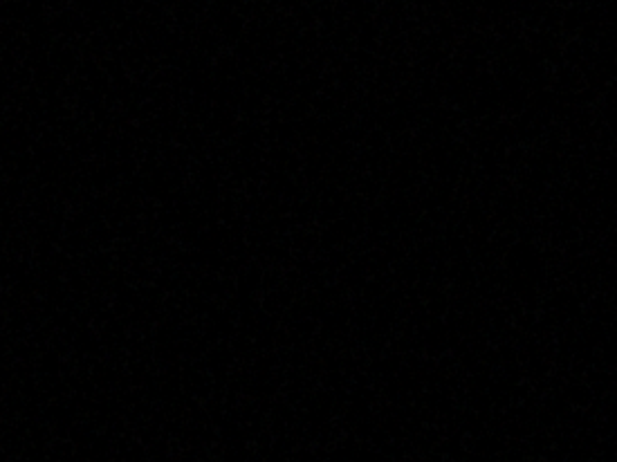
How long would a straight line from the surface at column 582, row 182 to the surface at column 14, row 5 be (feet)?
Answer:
approx 2.6 feet
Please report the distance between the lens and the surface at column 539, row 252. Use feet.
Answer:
4.4 feet.
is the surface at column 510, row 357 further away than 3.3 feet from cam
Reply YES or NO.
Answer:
YES
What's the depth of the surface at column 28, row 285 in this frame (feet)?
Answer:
The camera is 3.9 feet from the surface at column 28, row 285.
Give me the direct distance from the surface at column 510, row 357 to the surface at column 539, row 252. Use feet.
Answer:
Close to 0.5 feet.
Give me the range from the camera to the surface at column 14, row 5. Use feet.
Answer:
3.6 feet from the camera.
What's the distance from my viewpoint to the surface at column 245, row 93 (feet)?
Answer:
Looks like 3.9 feet.
